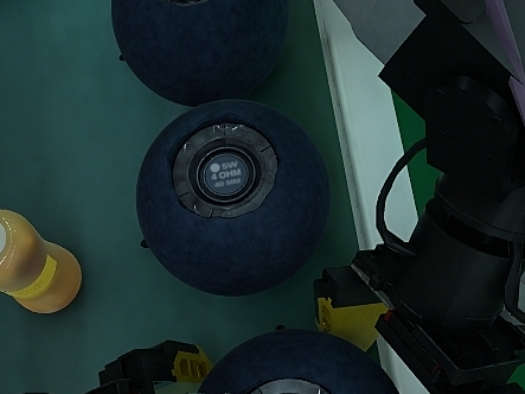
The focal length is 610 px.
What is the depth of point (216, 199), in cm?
37.0
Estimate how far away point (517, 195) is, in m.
0.263
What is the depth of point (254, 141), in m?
0.374
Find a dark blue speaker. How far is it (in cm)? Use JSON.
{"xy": [222, 235], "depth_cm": 35.6}
